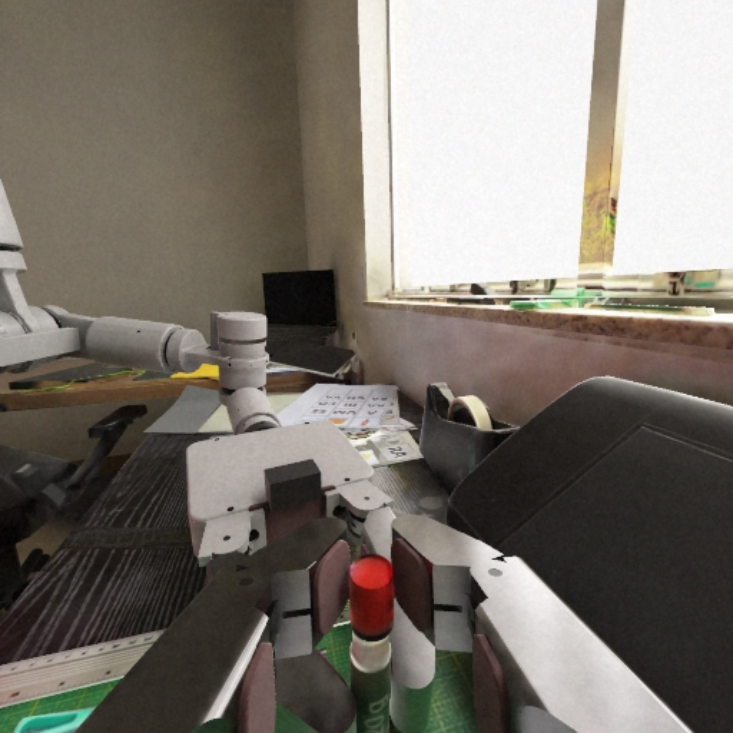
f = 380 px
The red glue cap seen at [375, 570]: more than 72 mm from the lens or not? True or false?
Answer: true
Of the point at [445, 441] and the point at [544, 536], which lies nearer to the camera?
Answer: The point at [544, 536], by the look of it.
Please identify which of the point at [327, 597] and the point at [375, 420] is nearest the camera.
Answer: The point at [327, 597], by the look of it.
Camera distance of the point at [96, 382]?
Answer: 1077 mm, roughly.
how far the red glue cap seen at [375, 570] from the point at [445, 441]
Answer: Somewhere around 320 mm.
